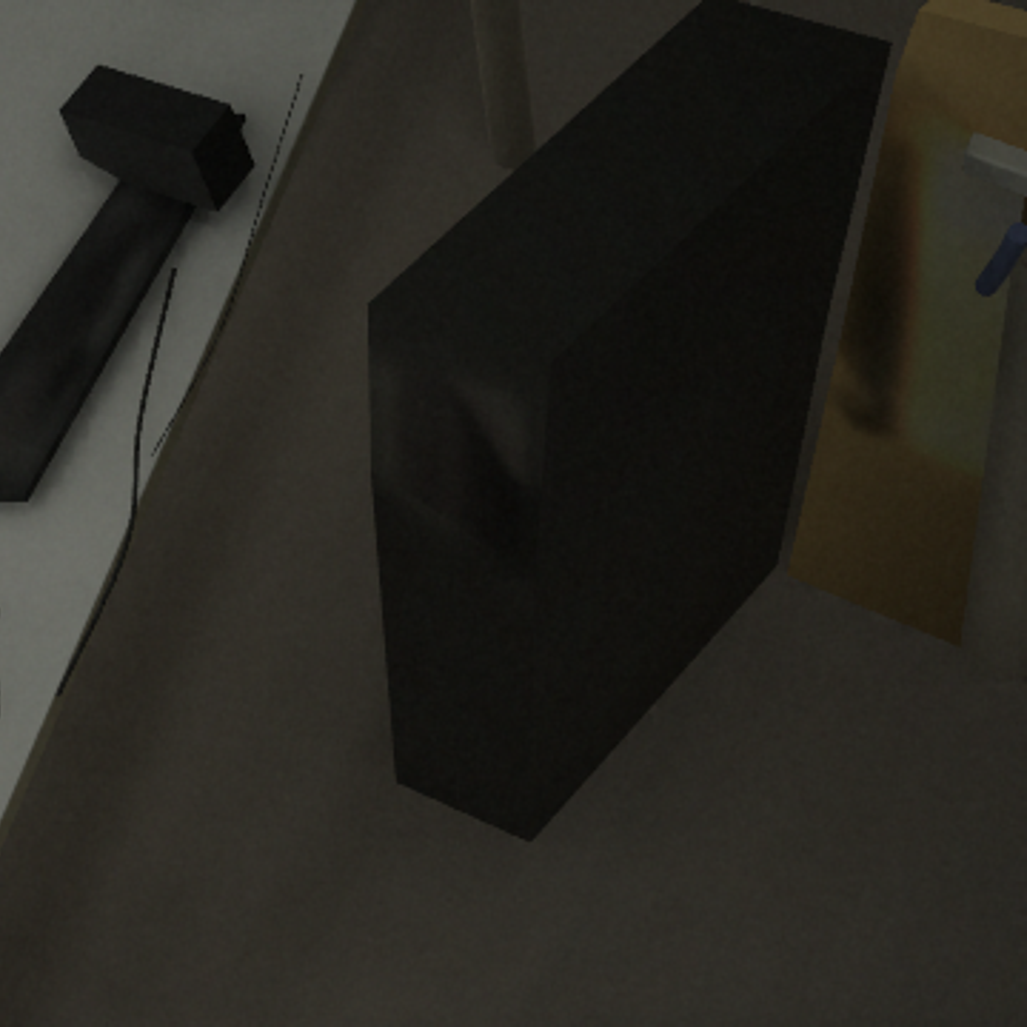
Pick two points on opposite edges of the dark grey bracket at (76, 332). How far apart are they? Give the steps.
Real size ≈ 26.5 cm
Edge pixels: (7, 502), (177, 88)
Apparent size = √((177 - 7)² + (502 - 88)²) = 448 px
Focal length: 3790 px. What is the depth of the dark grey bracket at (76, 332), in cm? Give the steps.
Depth = focal length · real size / apparent size = 3790 · 26.5 / 448 = 224.2 cm
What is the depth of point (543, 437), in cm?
214.0
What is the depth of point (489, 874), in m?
2.874
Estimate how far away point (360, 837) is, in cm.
290.2
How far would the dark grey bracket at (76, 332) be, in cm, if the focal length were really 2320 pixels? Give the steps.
Depth = focal length · real size / apparent size = 2320 · 26.5 / 448 = 137.2 cm
